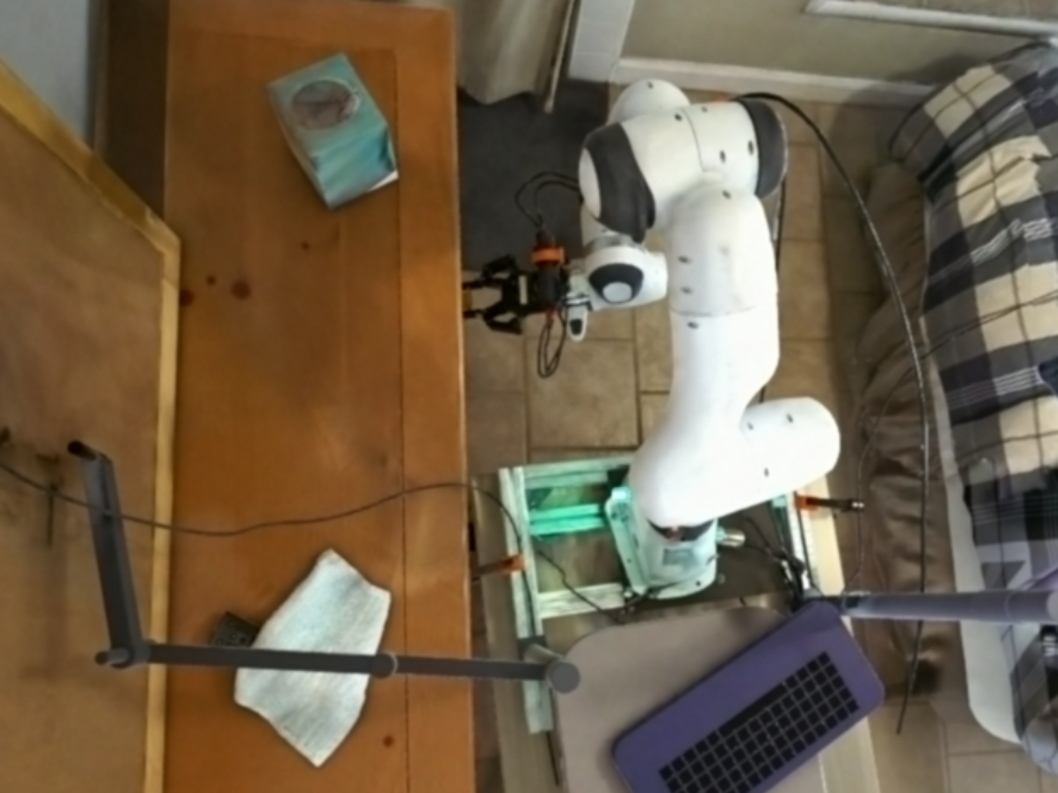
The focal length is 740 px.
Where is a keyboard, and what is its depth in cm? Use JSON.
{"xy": [825, 691], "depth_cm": 101.8}
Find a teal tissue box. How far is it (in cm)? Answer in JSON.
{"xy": [350, 143], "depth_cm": 95.9}
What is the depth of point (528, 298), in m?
1.253
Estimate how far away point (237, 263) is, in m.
1.029
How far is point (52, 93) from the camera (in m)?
0.947
